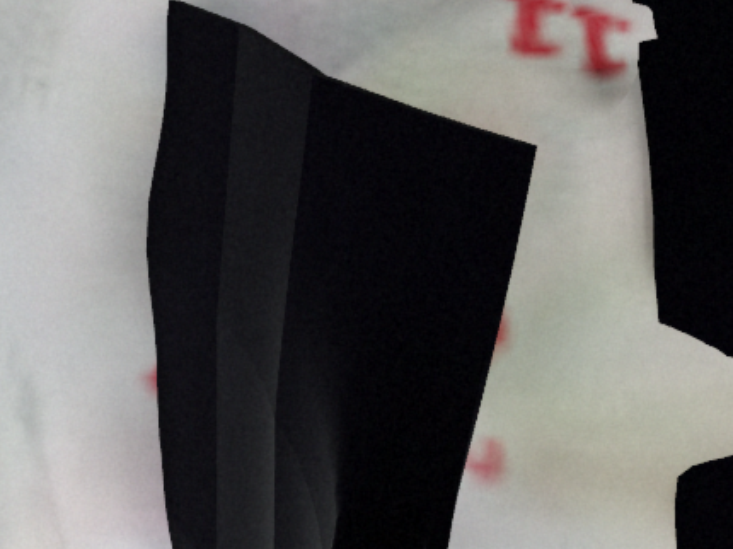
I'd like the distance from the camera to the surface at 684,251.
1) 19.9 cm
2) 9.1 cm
1
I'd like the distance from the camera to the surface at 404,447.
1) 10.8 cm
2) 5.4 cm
1
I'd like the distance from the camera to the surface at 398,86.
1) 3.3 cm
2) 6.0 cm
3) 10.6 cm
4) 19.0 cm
4
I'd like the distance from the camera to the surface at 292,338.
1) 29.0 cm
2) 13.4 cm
2
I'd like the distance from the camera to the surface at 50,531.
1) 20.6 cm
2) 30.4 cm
1
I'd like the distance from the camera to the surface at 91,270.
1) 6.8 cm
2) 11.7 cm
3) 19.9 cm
3
